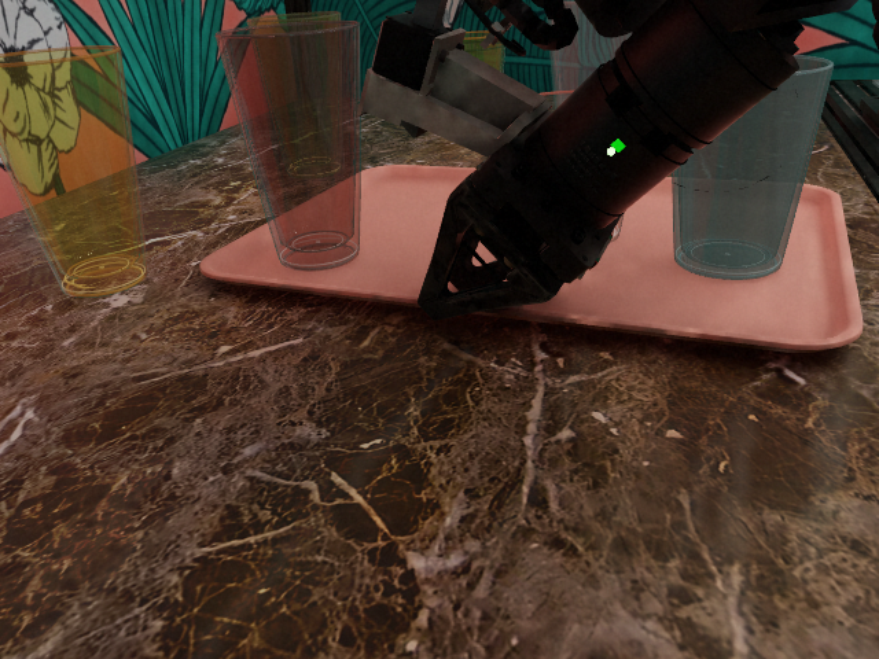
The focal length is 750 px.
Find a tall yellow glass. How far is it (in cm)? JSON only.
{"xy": [83, 91], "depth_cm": 41.1}
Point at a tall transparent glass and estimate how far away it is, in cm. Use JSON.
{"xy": [300, 147], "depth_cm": 43.3}
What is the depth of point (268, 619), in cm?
22.9
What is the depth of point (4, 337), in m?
0.424
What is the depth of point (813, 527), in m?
0.251
